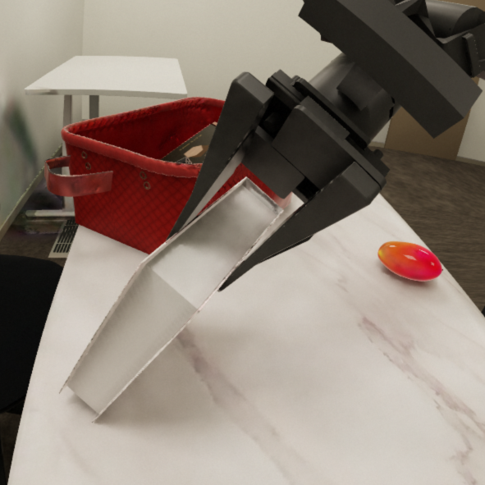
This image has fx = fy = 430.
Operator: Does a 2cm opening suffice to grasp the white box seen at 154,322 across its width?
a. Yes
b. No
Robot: b. No
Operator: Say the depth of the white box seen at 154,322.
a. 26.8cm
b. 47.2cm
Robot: a. 26.8cm
